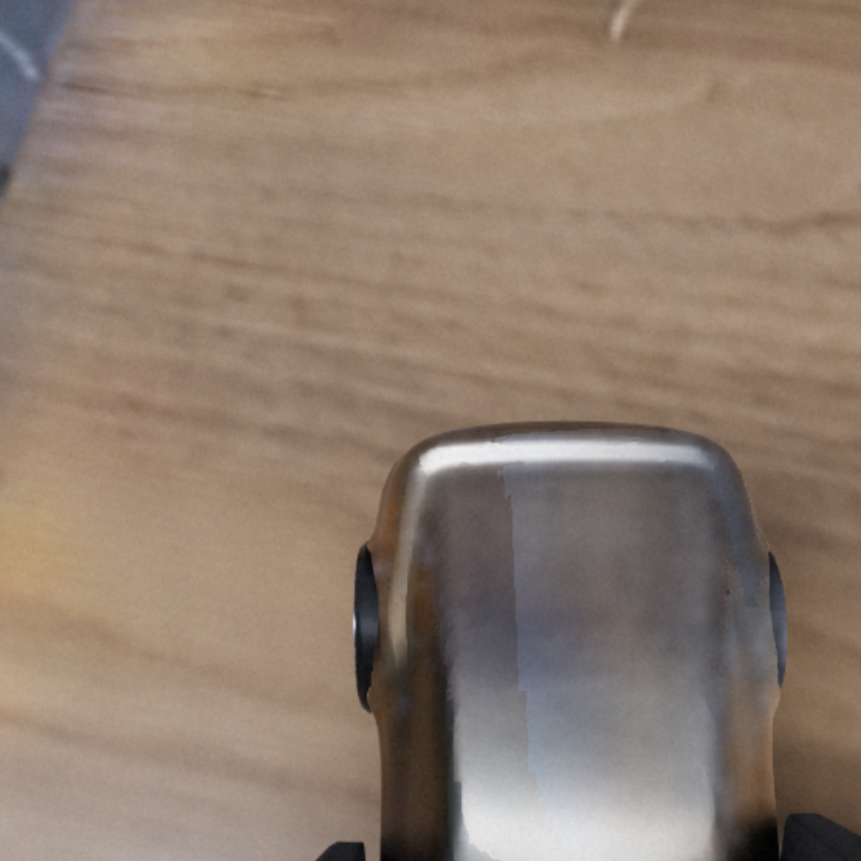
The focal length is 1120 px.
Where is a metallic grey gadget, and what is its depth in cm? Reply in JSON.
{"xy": [648, 579], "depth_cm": 9.7}
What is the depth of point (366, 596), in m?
0.10
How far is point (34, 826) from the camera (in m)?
0.15
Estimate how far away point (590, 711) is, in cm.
9.2
